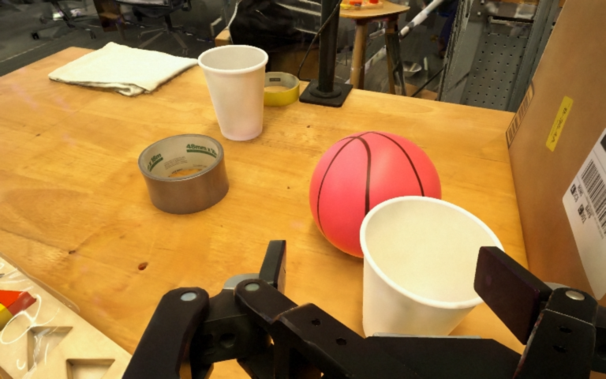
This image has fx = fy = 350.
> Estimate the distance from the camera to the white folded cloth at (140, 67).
64.8 centimeters.
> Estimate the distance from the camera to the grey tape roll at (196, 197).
37.9 centimeters.
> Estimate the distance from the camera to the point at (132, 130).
52.0 centimeters.
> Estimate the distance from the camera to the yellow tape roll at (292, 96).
57.7 centimeters.
